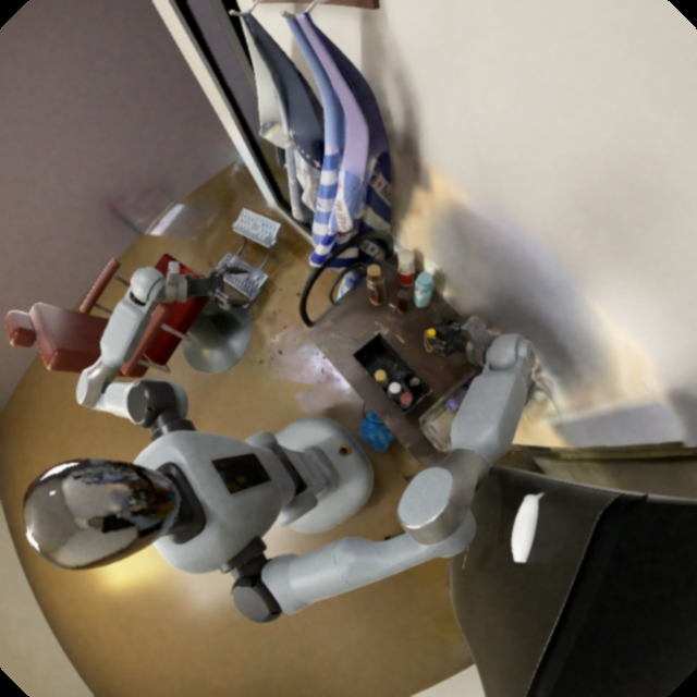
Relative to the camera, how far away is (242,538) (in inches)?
18.34

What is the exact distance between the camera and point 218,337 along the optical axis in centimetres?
197.8

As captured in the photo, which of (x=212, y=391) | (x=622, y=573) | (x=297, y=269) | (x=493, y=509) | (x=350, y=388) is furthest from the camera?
(x=297, y=269)

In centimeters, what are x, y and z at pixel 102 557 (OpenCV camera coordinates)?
(-27.2, 23.1, 23.5)

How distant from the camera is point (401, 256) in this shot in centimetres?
92.6

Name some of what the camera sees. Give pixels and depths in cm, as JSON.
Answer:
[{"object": "neck duster brush", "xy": [406, 276], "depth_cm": 98.9}, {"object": "striped barber cape", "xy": [344, 208], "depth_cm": 60.3}]

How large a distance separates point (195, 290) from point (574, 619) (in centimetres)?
97.7

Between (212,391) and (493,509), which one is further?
(212,391)

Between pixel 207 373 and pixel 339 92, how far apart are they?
76.07 inches

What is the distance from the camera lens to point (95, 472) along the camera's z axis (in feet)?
0.870

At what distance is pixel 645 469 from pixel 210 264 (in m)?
2.741

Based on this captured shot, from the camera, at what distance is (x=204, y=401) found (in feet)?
6.481

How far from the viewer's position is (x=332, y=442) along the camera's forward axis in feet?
4.975

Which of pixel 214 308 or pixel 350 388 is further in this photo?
pixel 214 308

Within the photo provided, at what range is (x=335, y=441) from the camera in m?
1.516

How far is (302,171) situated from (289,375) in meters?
1.310

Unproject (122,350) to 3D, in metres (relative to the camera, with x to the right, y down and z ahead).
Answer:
(-0.596, 0.004, 0.718)

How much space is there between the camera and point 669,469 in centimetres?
53.7
